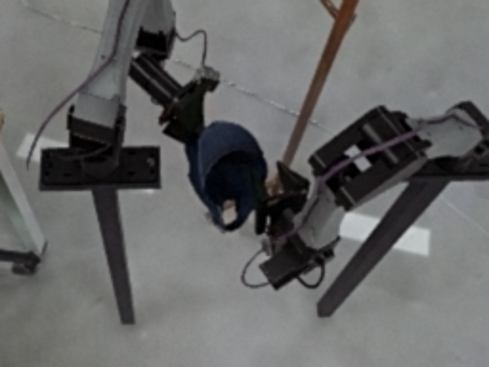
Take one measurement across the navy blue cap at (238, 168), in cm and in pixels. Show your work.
Real span ≈ 14.7 cm
Edge pixels: (194, 190), (263, 156)
Span in pixels = √((263 − 194)² + (190 − 156)²) = 77 px
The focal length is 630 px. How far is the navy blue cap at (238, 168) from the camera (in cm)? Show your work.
Depth = focal length × real span ÷ span in pixels = 630 × 14.7 ÷ 77 = 120.3 cm
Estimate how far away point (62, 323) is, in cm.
198.5
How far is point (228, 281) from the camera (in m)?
2.057
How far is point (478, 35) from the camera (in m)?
2.493
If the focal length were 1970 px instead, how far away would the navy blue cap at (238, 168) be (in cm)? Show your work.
Depth = focal length × real span ÷ span in pixels = 1970 × 14.7 ÷ 77 = 376.1 cm
